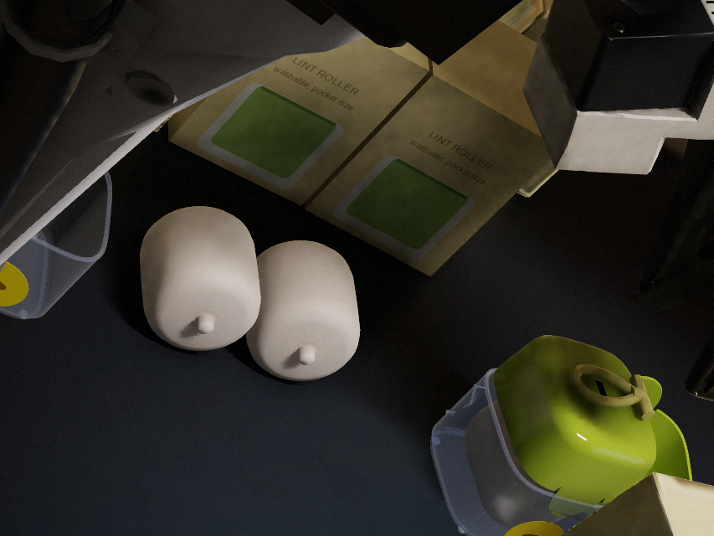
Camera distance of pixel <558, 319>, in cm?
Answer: 84.3 centimeters
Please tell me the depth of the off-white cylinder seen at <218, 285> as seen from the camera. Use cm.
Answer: 68.5 centimeters
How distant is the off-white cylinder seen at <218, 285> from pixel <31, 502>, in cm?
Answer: 8.9 centimeters
